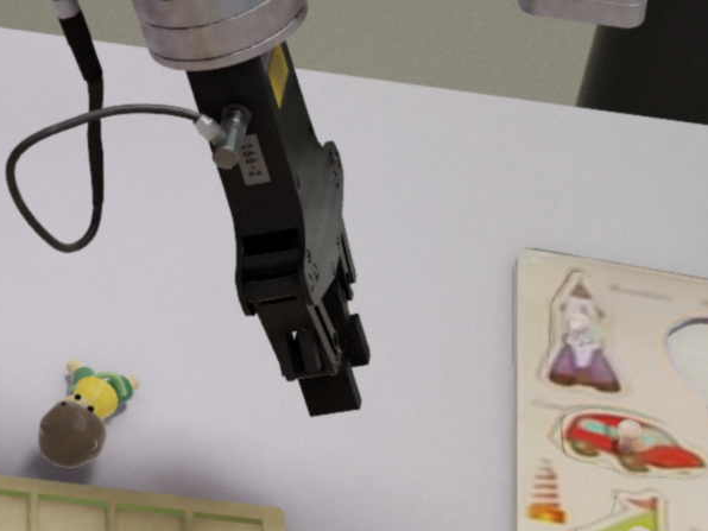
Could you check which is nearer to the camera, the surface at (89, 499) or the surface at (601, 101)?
The surface at (89, 499)

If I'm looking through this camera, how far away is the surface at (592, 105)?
2.00 metres

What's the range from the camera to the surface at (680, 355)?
1.67 metres

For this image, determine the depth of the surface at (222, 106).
1.40 metres

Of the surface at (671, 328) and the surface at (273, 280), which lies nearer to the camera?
The surface at (273, 280)

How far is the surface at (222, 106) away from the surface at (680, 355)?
0.34 metres

